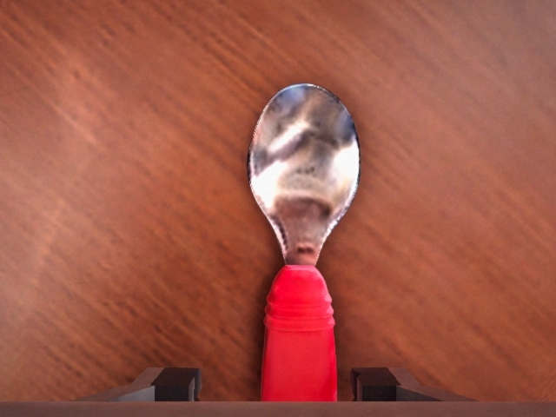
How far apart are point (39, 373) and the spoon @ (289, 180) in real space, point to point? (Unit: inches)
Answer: 3.9in
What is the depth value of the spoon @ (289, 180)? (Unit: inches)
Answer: 5.0in
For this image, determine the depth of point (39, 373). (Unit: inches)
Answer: 5.3in
